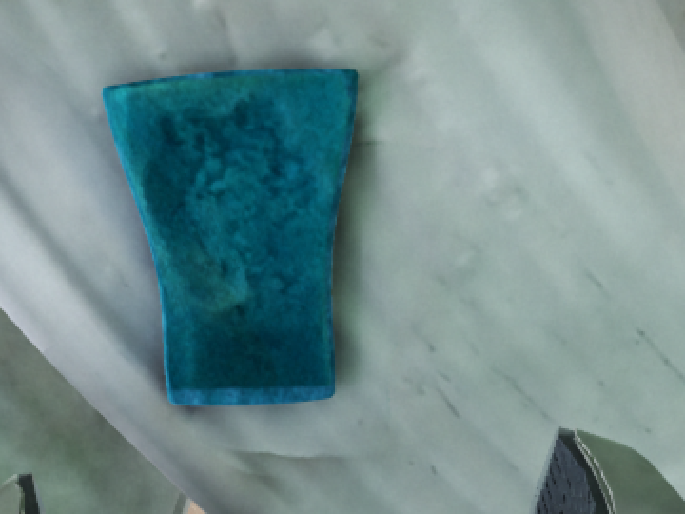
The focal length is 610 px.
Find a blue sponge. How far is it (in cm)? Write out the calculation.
Pixel: (274, 185)
Edges: (230, 70), (230, 405)
Size in pixels = 405 - 70 = 335 px
Real size ~ 11.4 cm
Distance = focal length * real size / size in pixels = 610 * 11.4 / 335 = 20.8 cm
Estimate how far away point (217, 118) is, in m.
0.192
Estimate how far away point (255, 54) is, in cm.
20.2
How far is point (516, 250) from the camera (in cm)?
22.5
